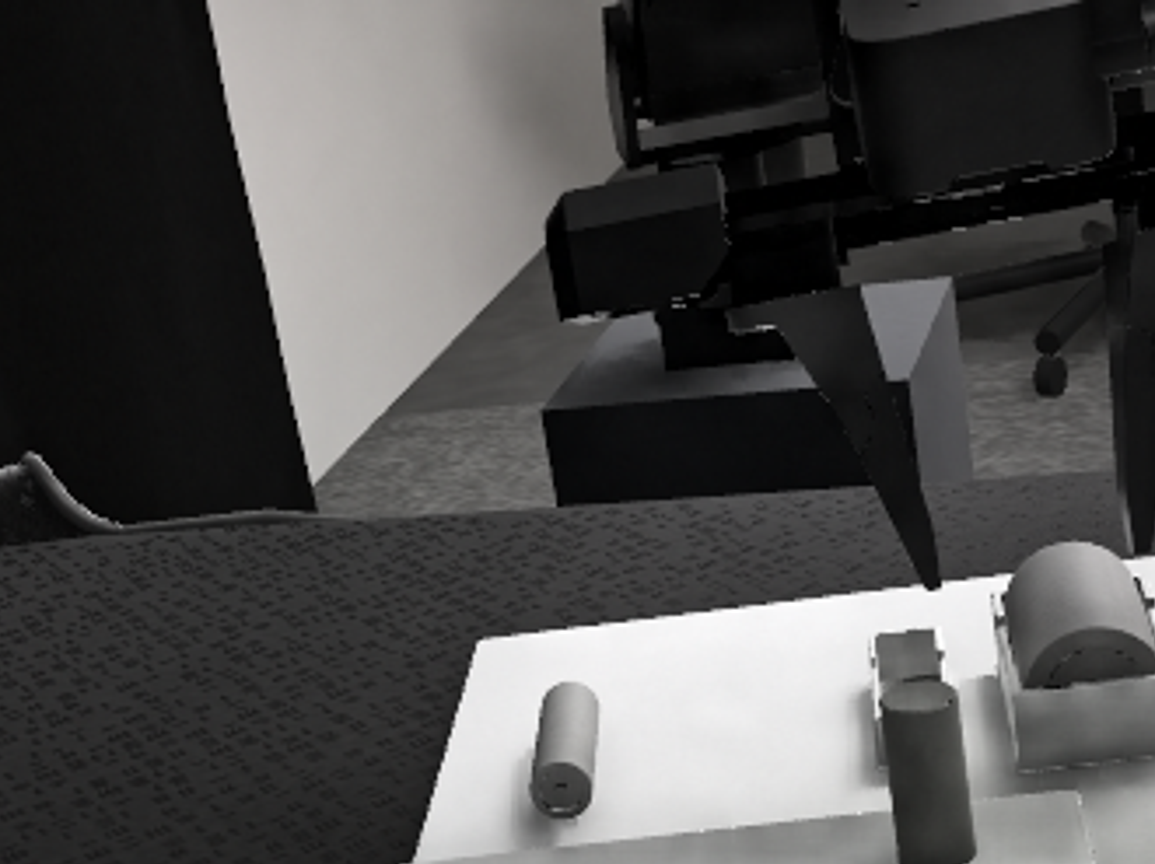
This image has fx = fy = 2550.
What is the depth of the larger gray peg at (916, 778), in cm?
49.7
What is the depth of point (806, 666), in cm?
67.0
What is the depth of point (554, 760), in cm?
60.3
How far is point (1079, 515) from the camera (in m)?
0.76
